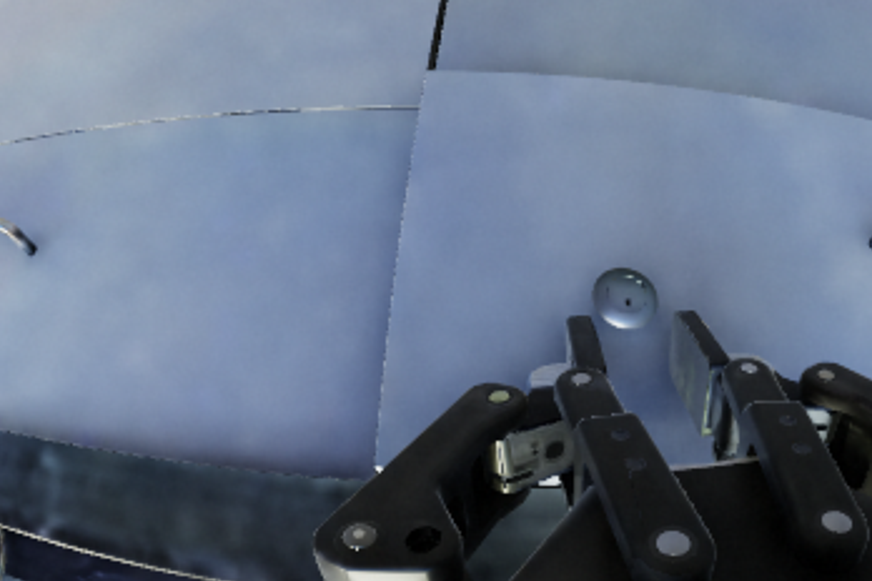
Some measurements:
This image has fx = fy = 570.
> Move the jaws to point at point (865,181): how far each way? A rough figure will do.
Needs 0.13 m to the right and 0.04 m up to point at point (865,181).
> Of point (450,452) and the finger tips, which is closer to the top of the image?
The finger tips are closer to the top edge than point (450,452).
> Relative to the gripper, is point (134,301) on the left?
yes
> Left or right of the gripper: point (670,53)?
Right, as far as I can tell.
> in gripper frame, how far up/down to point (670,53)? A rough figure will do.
The TCP, moving up or down in the tool frame to center on point (670,53), needs to go 0.10 m up.
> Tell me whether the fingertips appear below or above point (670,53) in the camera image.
The fingertips appear below point (670,53) in the camera image.
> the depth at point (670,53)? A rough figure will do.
Roughly 0.29 m.
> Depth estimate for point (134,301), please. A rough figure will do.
Roughly 0.20 m from the viewpoint.
